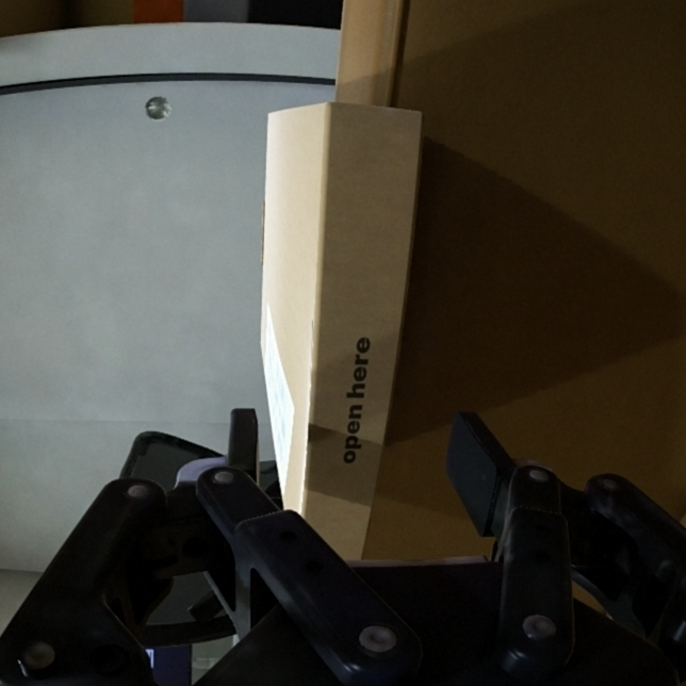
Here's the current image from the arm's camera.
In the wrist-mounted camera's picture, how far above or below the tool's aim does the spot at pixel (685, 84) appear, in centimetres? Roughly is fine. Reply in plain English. Roughly 13 cm up.
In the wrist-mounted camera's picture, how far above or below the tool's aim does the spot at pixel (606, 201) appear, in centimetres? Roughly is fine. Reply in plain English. Roughly 8 cm up.
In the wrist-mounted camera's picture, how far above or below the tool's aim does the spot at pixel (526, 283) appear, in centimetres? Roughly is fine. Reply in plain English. Roughly 4 cm up.
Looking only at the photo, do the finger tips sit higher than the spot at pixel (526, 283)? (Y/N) N.
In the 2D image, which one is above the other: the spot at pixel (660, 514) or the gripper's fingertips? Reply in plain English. In the 2D image, the gripper's fingertips are above the spot at pixel (660, 514).
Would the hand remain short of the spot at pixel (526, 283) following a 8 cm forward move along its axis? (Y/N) N
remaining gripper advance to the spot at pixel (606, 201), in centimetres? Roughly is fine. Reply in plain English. 4 cm ahead.
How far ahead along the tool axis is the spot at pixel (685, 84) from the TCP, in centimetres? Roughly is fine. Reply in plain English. 3 cm.
